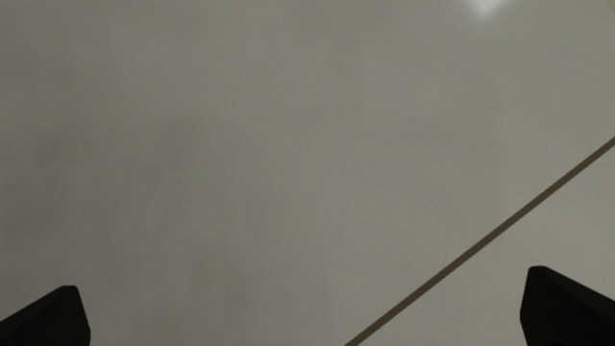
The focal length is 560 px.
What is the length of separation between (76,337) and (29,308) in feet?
0.05

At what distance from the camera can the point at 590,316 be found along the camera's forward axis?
0.288 feet

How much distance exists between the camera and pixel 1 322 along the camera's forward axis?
0.09m

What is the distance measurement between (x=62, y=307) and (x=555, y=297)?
89 millimetres

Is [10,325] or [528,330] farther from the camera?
[528,330]

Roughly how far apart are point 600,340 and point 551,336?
1.7 cm

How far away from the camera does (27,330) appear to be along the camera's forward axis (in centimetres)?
9.1

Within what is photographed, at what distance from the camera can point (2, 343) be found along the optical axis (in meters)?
0.08

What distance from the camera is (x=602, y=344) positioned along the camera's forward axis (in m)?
0.09

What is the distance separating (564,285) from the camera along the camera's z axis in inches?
3.85

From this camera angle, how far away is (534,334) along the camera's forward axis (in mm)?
109

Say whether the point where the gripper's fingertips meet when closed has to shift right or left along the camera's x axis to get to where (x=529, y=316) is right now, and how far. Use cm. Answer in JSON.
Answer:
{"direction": "right", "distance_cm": 4.5}

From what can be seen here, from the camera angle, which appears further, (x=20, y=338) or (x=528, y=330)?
(x=528, y=330)

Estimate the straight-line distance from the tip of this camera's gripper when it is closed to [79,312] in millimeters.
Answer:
45

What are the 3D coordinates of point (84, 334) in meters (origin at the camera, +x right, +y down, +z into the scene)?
(-0.045, 0.033, 0.113)

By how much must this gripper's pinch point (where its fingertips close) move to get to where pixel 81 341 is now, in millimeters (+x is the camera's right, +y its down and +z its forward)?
(-44, 8, -3)

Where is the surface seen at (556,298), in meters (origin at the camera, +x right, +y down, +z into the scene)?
(0.044, 0.022, 0.099)

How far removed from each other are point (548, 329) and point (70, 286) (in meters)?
0.09

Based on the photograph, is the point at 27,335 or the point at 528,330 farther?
the point at 528,330

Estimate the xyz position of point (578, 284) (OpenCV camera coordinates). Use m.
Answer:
(0.047, 0.020, 0.098)

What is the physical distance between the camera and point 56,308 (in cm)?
10.1

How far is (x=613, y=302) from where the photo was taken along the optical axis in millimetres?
90

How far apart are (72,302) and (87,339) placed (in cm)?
1.2
